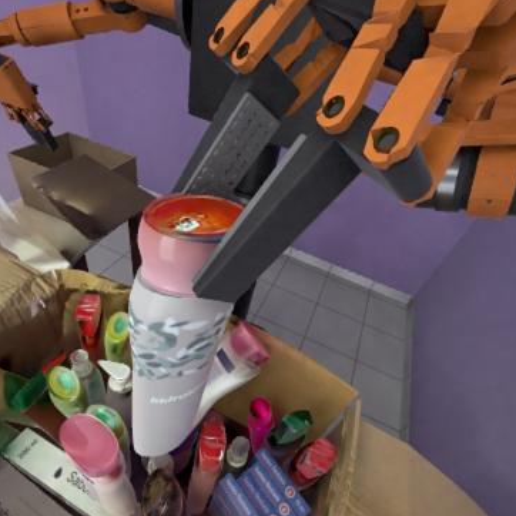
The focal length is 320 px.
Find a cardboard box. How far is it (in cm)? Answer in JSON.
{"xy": [107, 186], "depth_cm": 72.8}
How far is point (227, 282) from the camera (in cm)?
11.7
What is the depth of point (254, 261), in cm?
11.5
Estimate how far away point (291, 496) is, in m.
0.353
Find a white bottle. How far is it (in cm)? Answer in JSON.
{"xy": [107, 478], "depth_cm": 25.6}
